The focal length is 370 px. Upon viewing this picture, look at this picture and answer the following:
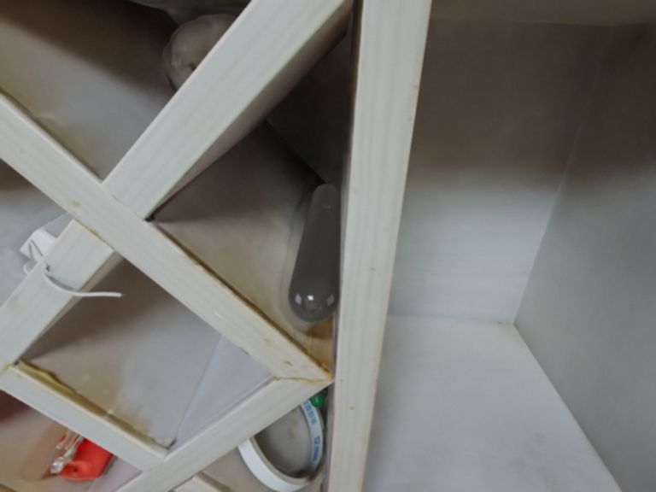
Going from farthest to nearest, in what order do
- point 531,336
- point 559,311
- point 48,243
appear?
point 531,336 > point 559,311 > point 48,243

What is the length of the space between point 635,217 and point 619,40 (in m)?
0.158

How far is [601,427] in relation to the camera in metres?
0.329

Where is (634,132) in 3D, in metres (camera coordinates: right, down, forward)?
(0.252, -0.093, 0.308)

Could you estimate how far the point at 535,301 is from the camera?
446 mm

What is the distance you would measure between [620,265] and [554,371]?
0.145m

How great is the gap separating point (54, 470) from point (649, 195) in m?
0.452

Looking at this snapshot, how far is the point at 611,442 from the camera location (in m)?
0.317

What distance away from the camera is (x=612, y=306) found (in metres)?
0.325

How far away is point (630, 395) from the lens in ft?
0.984

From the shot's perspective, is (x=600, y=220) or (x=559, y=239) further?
(x=559, y=239)

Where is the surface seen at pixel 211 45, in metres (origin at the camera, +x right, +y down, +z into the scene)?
(-0.066, -0.113, 0.210)

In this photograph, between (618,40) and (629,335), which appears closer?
(629,335)

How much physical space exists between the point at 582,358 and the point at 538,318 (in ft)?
0.267

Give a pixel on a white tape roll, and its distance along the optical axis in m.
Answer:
[265,469], 0.238 m

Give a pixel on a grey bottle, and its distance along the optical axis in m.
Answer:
(322,221), 0.237 m

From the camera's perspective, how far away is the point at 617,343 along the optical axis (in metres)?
0.317

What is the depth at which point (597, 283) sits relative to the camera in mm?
344

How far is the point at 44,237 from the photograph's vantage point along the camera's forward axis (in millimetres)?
208
